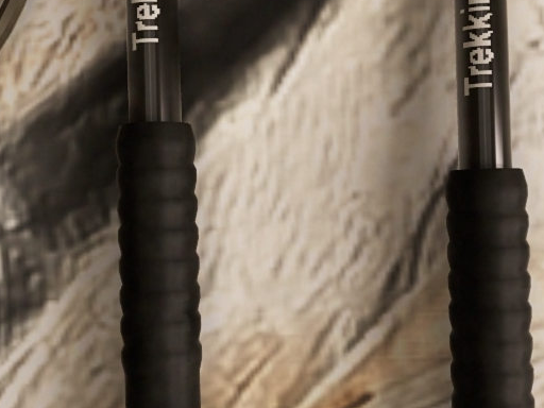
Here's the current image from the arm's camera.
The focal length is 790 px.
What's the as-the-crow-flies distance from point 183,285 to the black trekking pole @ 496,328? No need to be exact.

4 inches

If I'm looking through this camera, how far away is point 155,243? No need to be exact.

9 inches

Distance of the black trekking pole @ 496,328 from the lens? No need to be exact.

9 inches

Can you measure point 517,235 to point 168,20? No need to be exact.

5 inches

